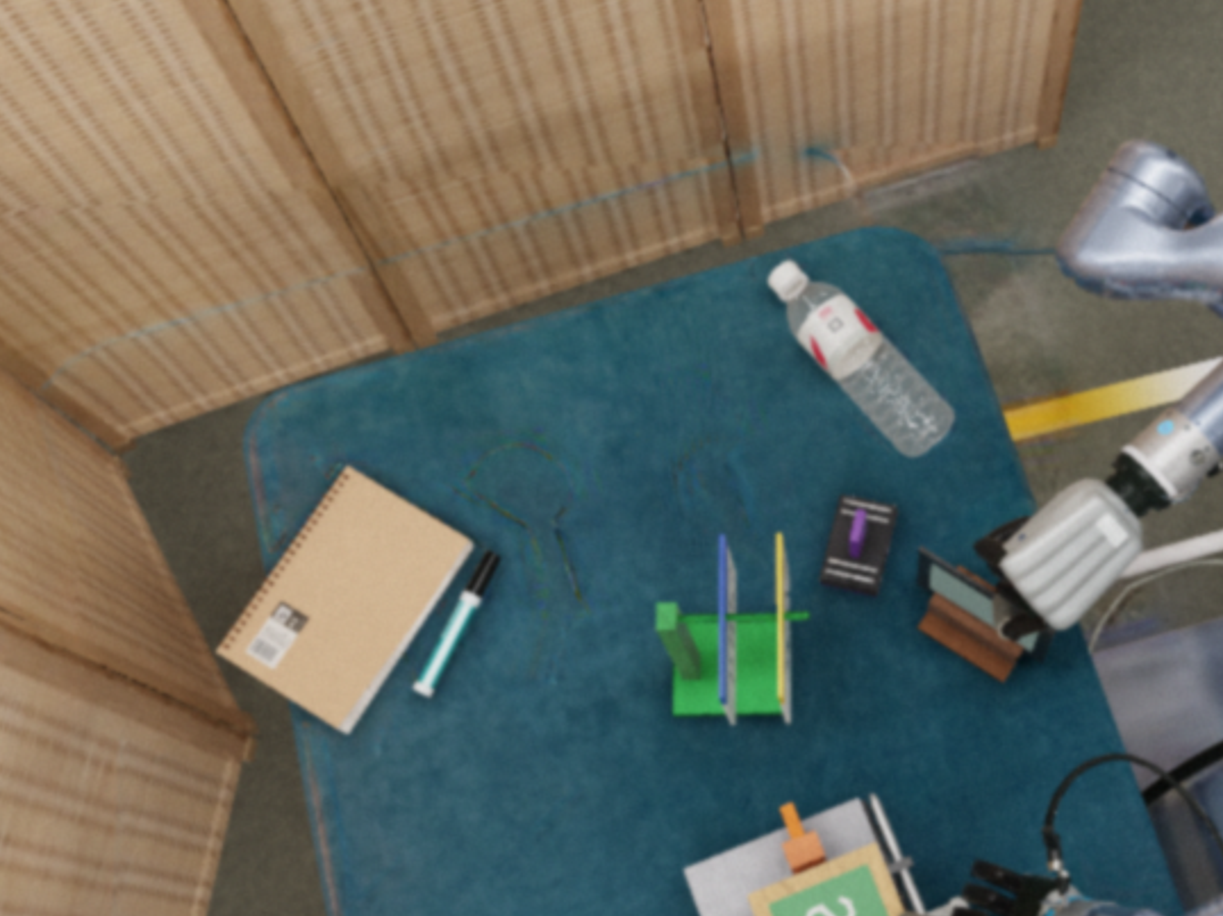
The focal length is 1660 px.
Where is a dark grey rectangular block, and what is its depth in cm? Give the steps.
Location: (860, 546)
Edge pixels: (847, 590), (869, 500)
Apparent size = sqrt((869 - 847)**2 + (590 - 500)**2) = 93 px
True size ~ 8.5 cm
Distance from the camera = focal length * true size / apparent size = 1660 * 8.5 / 93 = 151.7 cm
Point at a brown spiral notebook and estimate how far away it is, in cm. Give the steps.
Location: (355, 564)
Edge pixels: (280, 693), (407, 502)
Apparent size = sqrt((407 - 280)**2 + (693 - 502)**2) = 229 px
True size ~ 20.7 cm
Distance from the camera = focal length * true size / apparent size = 1660 * 20.7 / 229 = 150.1 cm
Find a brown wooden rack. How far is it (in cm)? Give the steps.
Location: (962, 623)
Edge pixels: (927, 610), (1015, 665)
Apparent size = sqrt((1015 - 927)**2 + (665 - 610)**2) = 104 px
True size ~ 9.1 cm
Distance from the camera = focal length * true size / apparent size = 1660 * 9.1 / 104 = 145.2 cm
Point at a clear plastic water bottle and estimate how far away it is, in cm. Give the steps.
Location: (844, 323)
Edge pixels: (789, 283), (938, 443)
Apparent size = sqrt((938 - 789)**2 + (443 - 283)**2) = 219 px
True size ~ 20.7 cm
Distance from the camera = focal length * true size / apparent size = 1660 * 20.7 / 219 = 156.9 cm
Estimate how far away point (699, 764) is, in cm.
146.7
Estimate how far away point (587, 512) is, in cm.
156.0
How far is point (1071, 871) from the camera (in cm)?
140.9
